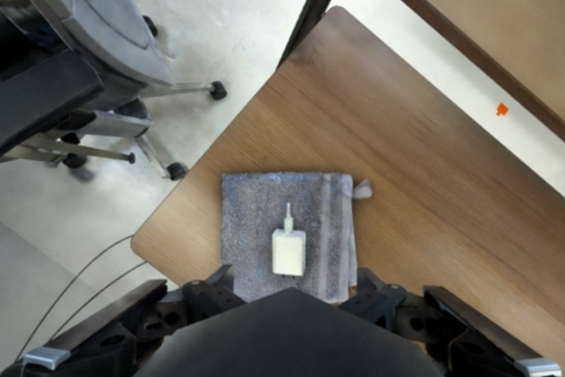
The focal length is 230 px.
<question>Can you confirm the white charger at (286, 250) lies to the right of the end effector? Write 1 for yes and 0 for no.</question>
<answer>0</answer>
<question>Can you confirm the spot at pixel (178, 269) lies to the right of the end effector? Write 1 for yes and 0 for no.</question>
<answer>0</answer>
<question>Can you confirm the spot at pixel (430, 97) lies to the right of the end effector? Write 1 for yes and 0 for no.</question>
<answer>1</answer>
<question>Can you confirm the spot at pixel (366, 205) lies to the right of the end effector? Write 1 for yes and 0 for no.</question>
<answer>1</answer>
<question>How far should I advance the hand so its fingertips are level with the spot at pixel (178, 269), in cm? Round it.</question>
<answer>Around 13 cm.</answer>
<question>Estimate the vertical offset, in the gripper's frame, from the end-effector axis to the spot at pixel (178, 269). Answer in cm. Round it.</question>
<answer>Down by 3 cm.</answer>
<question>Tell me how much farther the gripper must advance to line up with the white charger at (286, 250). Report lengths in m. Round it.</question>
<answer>Around 0.09 m.</answer>
